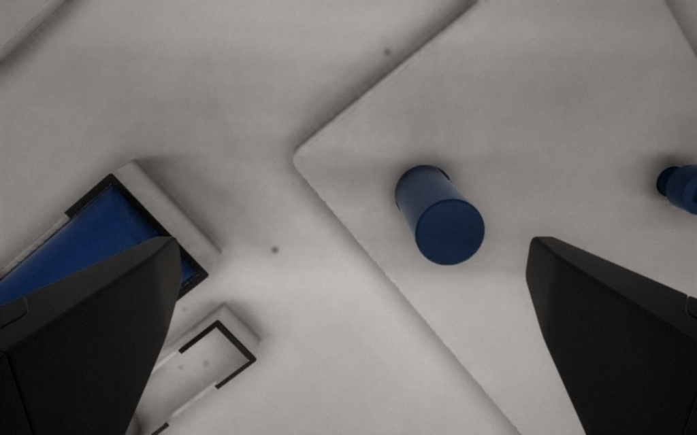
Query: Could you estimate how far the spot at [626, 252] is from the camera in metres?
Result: 0.166
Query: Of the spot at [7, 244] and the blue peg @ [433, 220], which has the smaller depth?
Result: blue peg @ [433, 220]
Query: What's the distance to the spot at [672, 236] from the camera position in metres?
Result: 0.165
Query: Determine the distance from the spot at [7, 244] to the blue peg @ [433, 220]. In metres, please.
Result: 0.135
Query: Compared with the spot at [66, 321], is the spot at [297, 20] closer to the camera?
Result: nope
